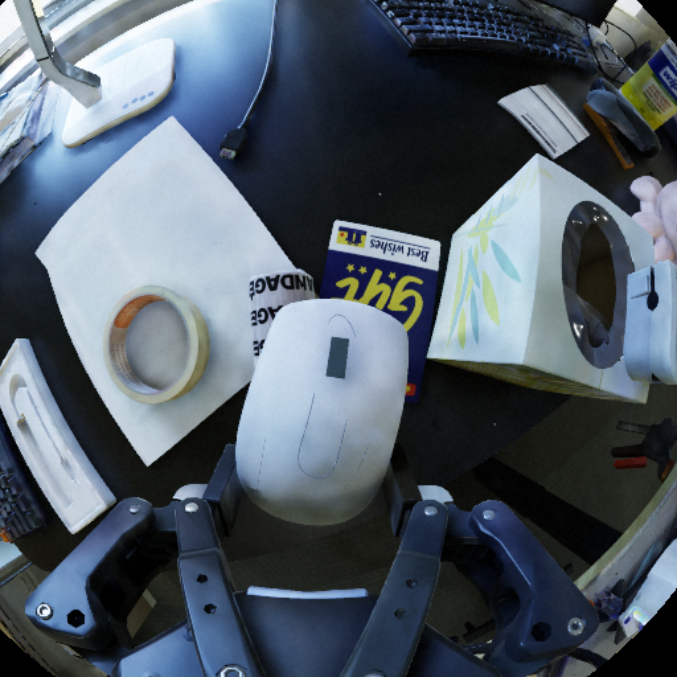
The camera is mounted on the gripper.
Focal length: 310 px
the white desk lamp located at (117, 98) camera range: 22.9 centimetres.
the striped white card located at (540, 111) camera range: 25.8 centimetres.
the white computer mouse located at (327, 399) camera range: 10.2 centimetres.
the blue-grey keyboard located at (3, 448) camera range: 19.7 centimetres.
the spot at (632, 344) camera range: 10.9 centimetres.
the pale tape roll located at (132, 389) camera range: 20.2 centimetres.
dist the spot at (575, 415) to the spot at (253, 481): 138.9 centimetres.
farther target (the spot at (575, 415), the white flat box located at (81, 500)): The spot at (575, 415).
